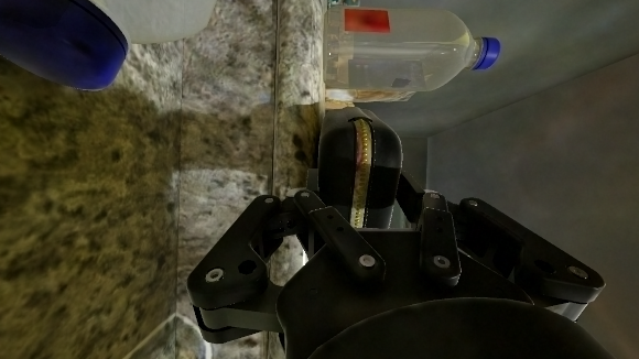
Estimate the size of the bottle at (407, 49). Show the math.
Real span ≈ 16.3 cm
Endpoints: (323, 46), (481, 52)
Apparent span = √((481 - 323)² + (52 - 46)²) = 158 px
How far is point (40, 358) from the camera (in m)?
0.097
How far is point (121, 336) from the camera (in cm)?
13.6
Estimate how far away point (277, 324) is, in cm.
7.0
